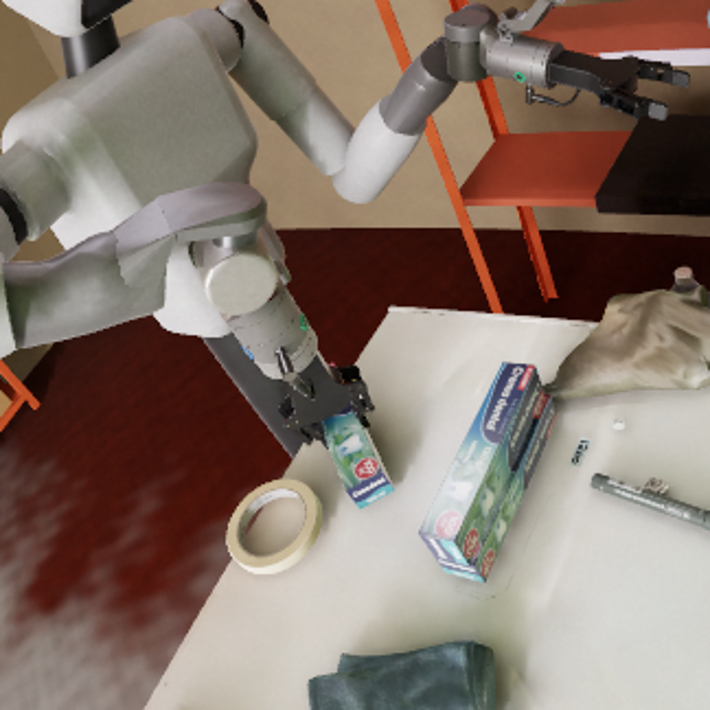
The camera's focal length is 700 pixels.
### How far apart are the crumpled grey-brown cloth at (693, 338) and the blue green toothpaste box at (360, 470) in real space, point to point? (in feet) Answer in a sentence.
Going straight from the crumpled grey-brown cloth at (693, 338) to the blue green toothpaste box at (360, 470) covers 1.1 feet.

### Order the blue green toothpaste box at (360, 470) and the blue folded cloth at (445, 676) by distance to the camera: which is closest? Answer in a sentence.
The nearer to the camera, of the blue green toothpaste box at (360, 470) and the blue folded cloth at (445, 676), is the blue folded cloth.

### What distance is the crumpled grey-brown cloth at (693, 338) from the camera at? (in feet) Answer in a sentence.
In this image, the depth of the crumpled grey-brown cloth at (693, 338) is roughly 1.9 feet.

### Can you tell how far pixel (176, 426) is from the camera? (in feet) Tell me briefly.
The depth of pixel (176, 426) is 8.1 feet.

